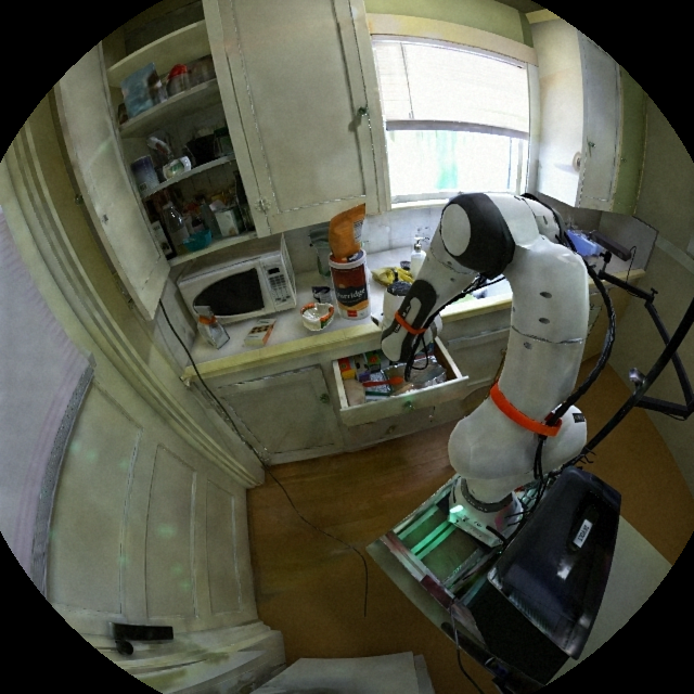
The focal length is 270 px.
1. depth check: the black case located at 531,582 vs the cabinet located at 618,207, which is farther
The cabinet is the farther one.
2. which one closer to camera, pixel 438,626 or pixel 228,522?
Pixel 438,626 is nearer.
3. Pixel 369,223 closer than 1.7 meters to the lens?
Yes.
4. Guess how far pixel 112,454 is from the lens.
About 0.56 meters.
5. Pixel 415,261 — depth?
Close to 1.07 meters.
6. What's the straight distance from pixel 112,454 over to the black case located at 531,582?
The distance is about 1.10 meters.
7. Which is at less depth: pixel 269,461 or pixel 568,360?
Going with pixel 568,360.
